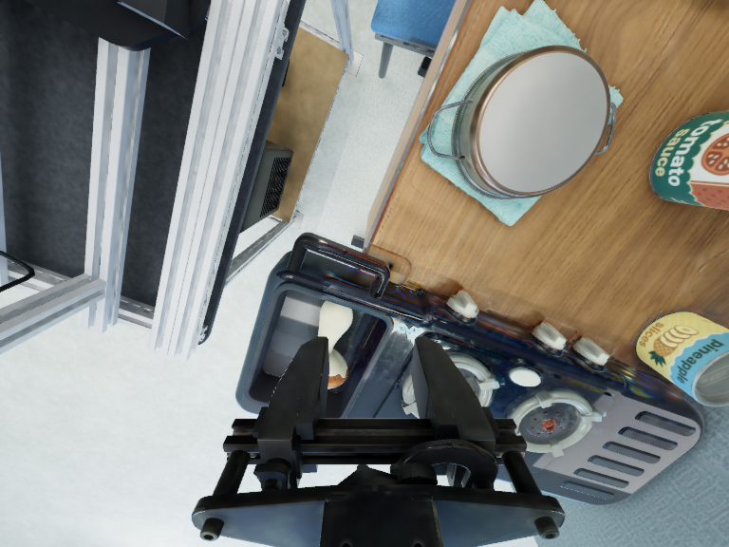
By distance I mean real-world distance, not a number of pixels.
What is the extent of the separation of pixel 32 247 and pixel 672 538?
739mm

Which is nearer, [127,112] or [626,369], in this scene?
[127,112]

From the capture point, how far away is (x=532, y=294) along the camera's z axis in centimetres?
26.6

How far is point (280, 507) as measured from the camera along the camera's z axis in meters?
0.071

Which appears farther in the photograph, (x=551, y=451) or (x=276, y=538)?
(x=551, y=451)

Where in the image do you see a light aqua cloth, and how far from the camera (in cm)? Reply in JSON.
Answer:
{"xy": [533, 28], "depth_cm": 18.0}

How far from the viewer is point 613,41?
188mm

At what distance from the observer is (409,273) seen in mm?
257

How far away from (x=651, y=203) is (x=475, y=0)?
0.215 metres

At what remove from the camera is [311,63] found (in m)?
0.617

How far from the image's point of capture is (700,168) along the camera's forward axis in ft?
0.611

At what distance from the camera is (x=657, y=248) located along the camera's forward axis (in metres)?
0.247

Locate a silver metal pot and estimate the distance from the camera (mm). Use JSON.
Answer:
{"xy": [499, 122], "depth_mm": 174}

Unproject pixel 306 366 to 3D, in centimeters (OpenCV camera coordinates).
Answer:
(-2.3, 3.7, 11.0)

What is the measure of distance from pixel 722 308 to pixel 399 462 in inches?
15.59

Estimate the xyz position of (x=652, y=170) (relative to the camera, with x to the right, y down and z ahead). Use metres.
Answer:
(0.230, -0.082, 0.218)

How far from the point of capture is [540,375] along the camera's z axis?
0.800 ft

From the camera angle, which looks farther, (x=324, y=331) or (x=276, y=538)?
(x=324, y=331)

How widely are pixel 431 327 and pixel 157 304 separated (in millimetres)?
260
